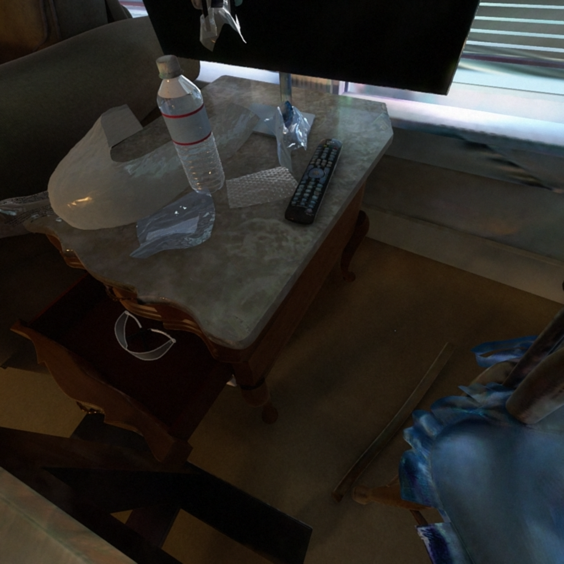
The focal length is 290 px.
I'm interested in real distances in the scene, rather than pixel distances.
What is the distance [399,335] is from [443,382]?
17.5 centimetres

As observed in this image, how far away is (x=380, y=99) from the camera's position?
780 millimetres

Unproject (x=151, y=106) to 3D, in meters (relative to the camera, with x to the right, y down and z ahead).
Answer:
(-0.319, -0.429, 0.697)

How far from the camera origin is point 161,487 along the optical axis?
0.470m

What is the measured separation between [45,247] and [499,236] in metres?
1.321

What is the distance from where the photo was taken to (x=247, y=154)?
0.580m

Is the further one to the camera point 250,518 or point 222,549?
point 222,549

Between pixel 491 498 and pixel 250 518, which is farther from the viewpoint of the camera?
pixel 250 518

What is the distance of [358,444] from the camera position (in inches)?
29.59

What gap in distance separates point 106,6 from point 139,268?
2.428 feet

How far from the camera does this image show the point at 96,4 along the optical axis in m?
0.658

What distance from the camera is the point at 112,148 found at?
2.082ft

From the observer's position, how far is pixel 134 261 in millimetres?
438

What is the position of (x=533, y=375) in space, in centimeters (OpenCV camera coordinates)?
(27.8, 10.3, 31.5)

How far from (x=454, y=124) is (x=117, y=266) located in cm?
78.5

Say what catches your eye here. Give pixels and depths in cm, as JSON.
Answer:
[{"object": "clear plastic water bottle", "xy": [194, 161], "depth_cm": 45.6}, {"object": "clear plastic bag", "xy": [296, 129], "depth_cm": 50.3}, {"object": "clear wrapper", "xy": [186, 215], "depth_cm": 47.6}, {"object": "eyewear", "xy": [120, 326], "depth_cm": 61.2}, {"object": "clear plastic packaging", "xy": [237, 195], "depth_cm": 50.0}, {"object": "curved translucent plastic sheet", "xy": [91, 191], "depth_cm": 42.6}]

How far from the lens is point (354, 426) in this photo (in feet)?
2.547

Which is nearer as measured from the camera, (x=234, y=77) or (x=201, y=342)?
(x=201, y=342)
